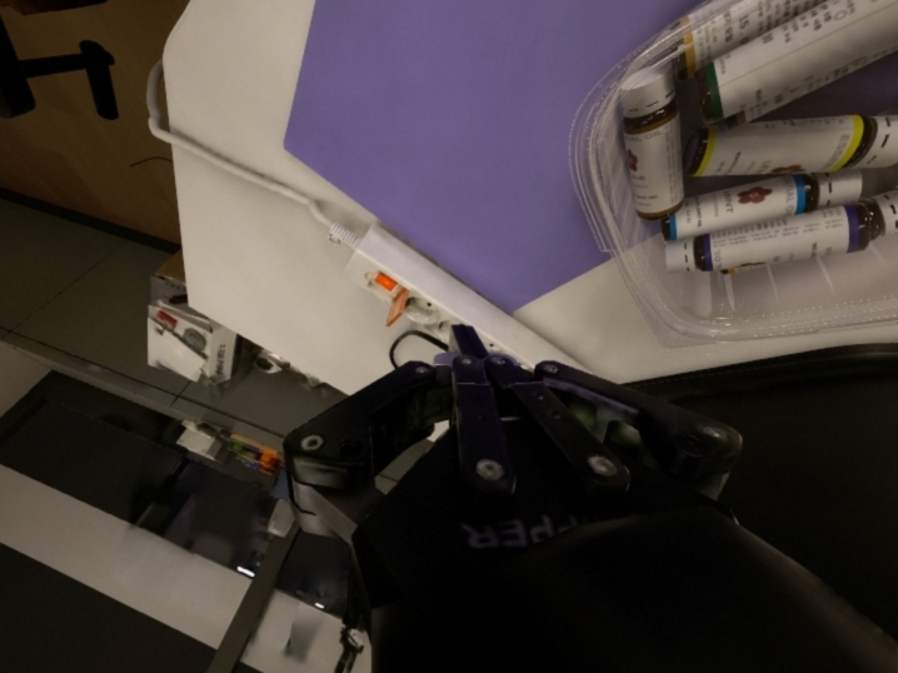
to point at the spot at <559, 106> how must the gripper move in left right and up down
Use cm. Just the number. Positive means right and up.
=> [6.5, 11.9]
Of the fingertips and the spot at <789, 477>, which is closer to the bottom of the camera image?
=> the spot at <789, 477>
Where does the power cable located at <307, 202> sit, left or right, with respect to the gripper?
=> left
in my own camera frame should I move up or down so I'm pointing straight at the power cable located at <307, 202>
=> up
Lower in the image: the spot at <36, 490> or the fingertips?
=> the spot at <36, 490>
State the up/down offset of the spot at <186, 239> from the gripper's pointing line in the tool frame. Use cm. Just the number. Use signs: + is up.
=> 1.1
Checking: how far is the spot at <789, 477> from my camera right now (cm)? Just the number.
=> 25.4
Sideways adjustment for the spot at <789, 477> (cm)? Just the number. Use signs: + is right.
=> 26.2
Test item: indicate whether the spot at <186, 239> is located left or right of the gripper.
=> left
